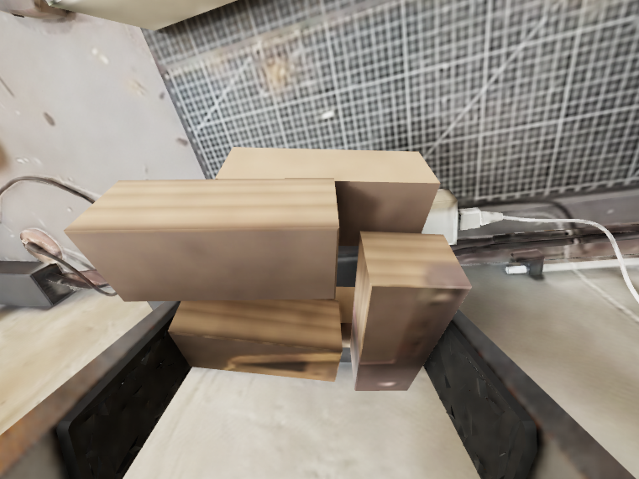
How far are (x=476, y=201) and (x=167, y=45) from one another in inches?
10.64

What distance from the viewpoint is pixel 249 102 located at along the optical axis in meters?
0.209

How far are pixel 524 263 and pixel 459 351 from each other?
21.6 cm

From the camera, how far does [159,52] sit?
7.98 inches

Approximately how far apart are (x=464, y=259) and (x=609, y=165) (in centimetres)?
11.6

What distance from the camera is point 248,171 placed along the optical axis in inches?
2.41

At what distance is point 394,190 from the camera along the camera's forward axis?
61 millimetres

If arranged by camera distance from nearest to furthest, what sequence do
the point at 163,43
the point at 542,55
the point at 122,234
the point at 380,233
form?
1. the point at 122,234
2. the point at 380,233
3. the point at 542,55
4. the point at 163,43

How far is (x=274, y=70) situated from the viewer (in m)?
0.195

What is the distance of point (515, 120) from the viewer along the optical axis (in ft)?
0.603

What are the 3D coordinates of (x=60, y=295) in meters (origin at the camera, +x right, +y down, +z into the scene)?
(-0.358, 0.078, 0.365)

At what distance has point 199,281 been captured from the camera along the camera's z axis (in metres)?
0.054

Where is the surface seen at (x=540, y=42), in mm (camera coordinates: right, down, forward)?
(136, -121, 161)

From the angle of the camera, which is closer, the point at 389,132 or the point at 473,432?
the point at 473,432

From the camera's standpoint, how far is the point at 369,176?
61mm

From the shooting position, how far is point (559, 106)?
0.575ft

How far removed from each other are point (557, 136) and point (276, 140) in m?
0.205

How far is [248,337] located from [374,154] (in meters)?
0.060

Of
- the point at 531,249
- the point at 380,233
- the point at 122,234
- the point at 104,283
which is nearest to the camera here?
the point at 122,234

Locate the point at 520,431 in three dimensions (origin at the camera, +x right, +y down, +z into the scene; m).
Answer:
(0.034, 0.032, 0.044)

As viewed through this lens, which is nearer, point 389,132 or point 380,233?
point 380,233

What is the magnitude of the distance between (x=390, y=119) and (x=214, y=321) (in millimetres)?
187

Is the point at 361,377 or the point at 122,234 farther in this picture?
the point at 361,377
